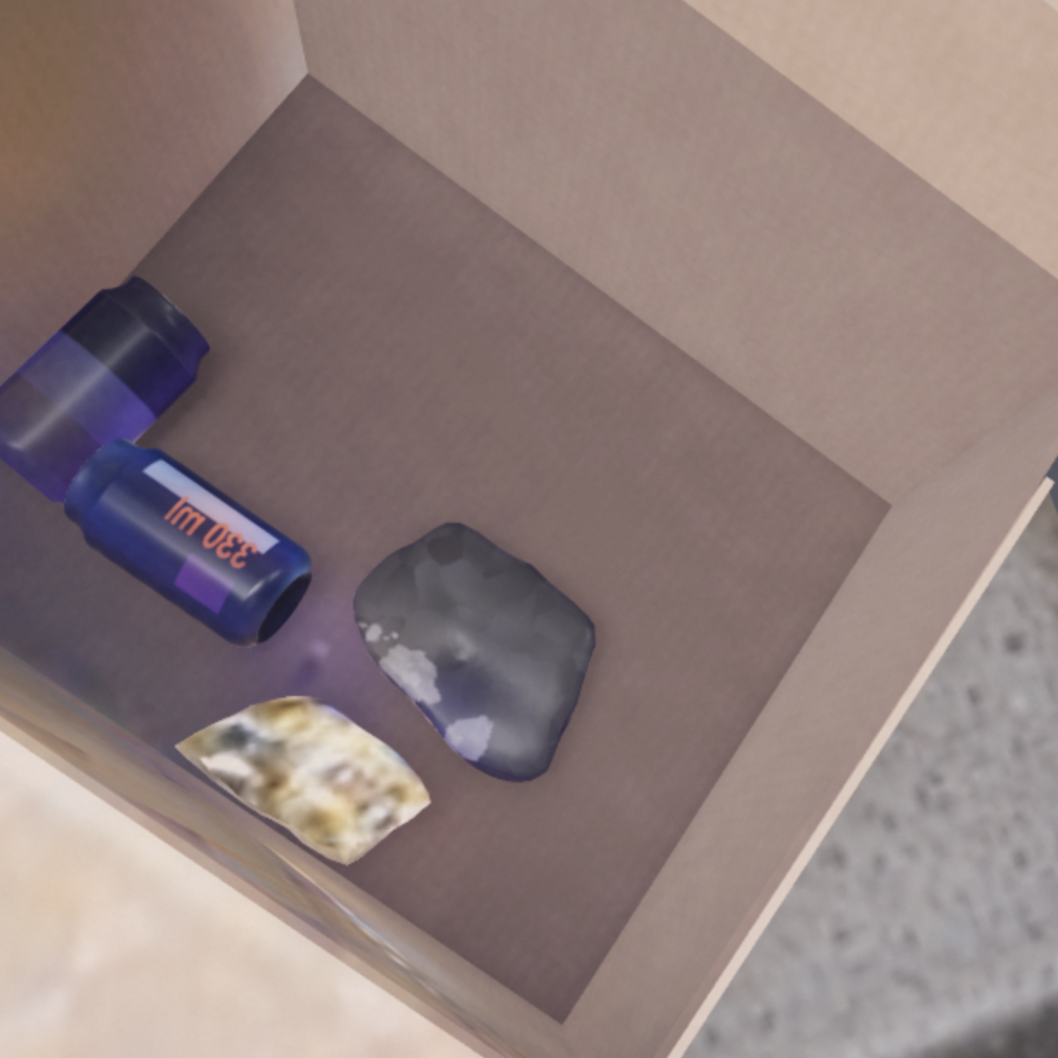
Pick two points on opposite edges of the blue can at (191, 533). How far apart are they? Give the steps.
Physical size ≈ 6.5 cm
Opposite edges: (152, 590), (221, 490)
Size in the image = √((221 − 152)² + (590 − 490)²) = 121 px
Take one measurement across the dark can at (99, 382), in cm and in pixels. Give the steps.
Physical size ≈ 12.1 cm
Opposite edges: (12, 467), (177, 308)
Size in the image = √((177 − 12)² + (467 − 308)²) = 229 px
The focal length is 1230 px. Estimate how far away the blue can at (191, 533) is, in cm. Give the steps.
Depth = focal length × physical size / size in the image = 1230 × 6.5 / 121 = 66.1 cm
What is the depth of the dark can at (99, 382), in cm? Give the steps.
Depth = focal length × physical size / size in the image = 1230 × 12.1 / 229 = 65.0 cm
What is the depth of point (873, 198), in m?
0.544
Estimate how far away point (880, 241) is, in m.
0.567
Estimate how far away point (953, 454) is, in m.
0.685
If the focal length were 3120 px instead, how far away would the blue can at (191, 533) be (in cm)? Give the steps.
Depth = focal length × physical size / size in the image = 3120 × 6.5 / 121 = 167.6 cm
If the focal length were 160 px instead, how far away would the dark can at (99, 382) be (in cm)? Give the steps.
Depth = focal length × physical size / size in the image = 160 × 12.1 / 229 = 8.5 cm
